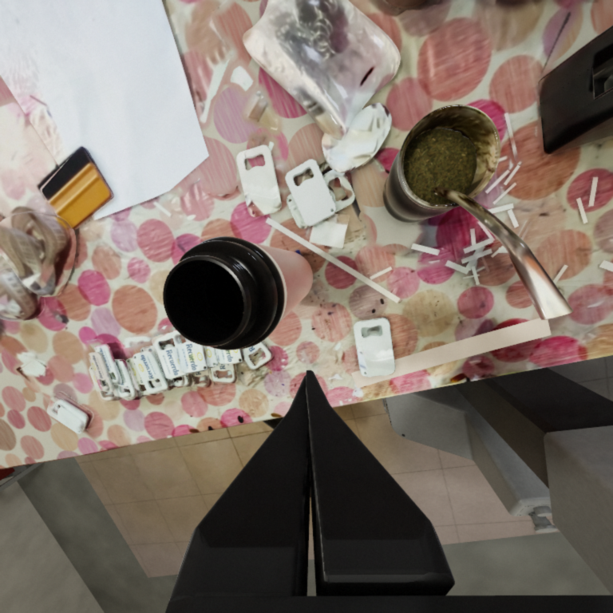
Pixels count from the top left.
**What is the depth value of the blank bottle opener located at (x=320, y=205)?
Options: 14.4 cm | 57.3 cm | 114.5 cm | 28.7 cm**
28.7 cm

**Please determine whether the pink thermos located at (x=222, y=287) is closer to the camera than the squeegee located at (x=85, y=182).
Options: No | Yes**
Yes

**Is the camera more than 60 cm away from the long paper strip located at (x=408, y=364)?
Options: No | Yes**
No

